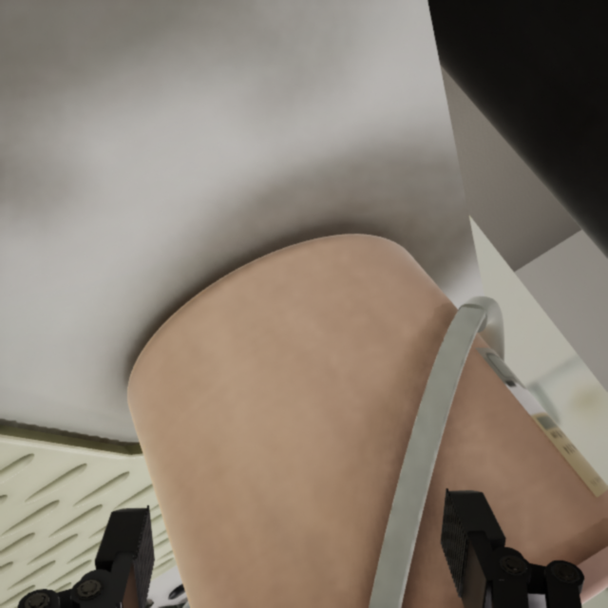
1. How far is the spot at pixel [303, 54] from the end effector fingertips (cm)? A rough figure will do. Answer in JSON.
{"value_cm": 13}
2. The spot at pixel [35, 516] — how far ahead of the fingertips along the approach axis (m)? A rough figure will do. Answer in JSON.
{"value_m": 0.16}
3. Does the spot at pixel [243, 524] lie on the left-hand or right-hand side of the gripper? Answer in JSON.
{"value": "left"}
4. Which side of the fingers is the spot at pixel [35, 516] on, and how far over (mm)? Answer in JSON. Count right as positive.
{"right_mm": -132}
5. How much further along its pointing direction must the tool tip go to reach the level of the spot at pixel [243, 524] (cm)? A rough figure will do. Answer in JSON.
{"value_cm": 4}
